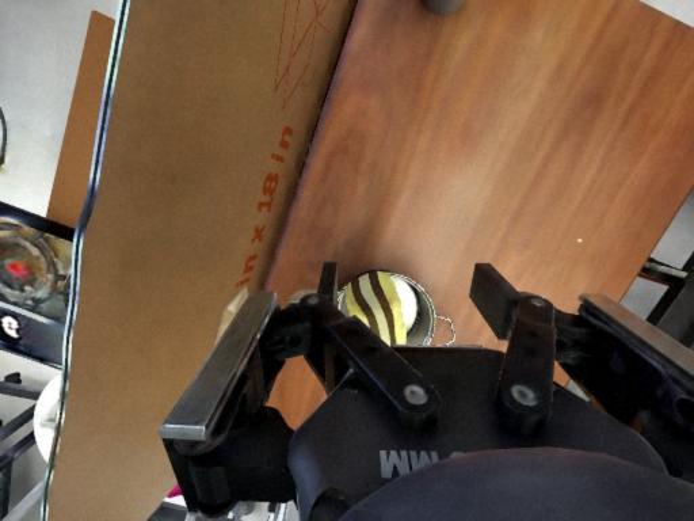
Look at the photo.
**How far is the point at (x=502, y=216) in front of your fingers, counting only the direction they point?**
12.8 centimetres.

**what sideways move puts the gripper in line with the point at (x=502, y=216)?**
Right: 11.3 centimetres.

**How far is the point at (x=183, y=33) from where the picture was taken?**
13.4 centimetres.

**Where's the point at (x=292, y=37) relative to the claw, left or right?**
Left.

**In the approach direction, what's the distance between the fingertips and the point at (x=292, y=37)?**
10.9 centimetres.

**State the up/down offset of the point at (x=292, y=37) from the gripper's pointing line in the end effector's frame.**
Up: 13.2 centimetres.

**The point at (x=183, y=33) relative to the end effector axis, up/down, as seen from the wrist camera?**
Up: 11.2 centimetres.

